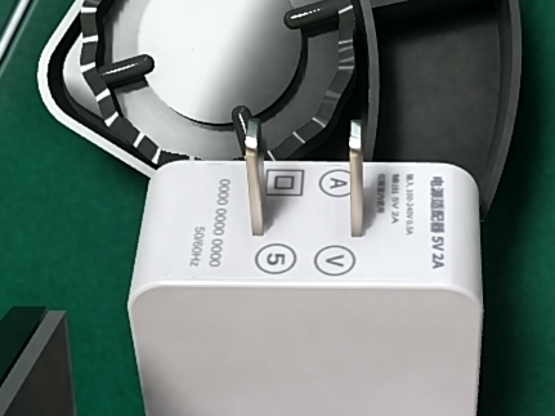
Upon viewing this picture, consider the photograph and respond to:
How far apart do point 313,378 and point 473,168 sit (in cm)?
4.5

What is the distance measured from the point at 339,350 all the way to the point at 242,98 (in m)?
0.042

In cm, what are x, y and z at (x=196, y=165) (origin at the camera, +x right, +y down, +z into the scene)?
(-1.1, -0.6, 21.2)

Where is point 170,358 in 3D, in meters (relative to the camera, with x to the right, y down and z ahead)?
(-0.014, 0.020, 0.207)

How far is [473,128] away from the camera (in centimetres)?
23.2

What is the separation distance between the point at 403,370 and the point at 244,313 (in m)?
0.023

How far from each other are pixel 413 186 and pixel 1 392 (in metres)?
0.068

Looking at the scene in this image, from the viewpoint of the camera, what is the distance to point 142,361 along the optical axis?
0.207m

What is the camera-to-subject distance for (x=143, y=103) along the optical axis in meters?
0.229

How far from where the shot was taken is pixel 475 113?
232 mm

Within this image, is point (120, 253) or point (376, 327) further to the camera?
point (120, 253)

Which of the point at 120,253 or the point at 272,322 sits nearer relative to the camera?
the point at 272,322

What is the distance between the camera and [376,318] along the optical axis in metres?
0.199

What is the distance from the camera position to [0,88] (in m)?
0.255

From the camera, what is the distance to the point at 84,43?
0.224m

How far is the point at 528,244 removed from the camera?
0.808 feet

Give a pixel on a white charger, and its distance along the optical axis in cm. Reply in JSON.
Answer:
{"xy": [296, 407], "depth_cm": 21.2}
